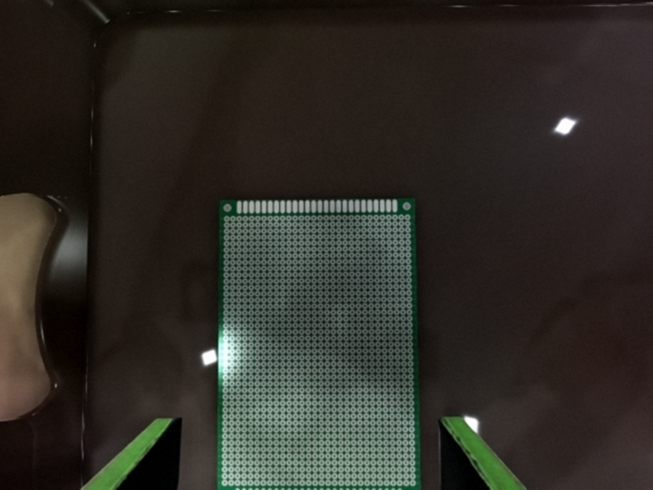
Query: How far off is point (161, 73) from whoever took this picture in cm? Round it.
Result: About 12 cm.
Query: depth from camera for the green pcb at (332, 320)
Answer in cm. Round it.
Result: About 11 cm.
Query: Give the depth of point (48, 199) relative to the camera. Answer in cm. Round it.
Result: About 11 cm.
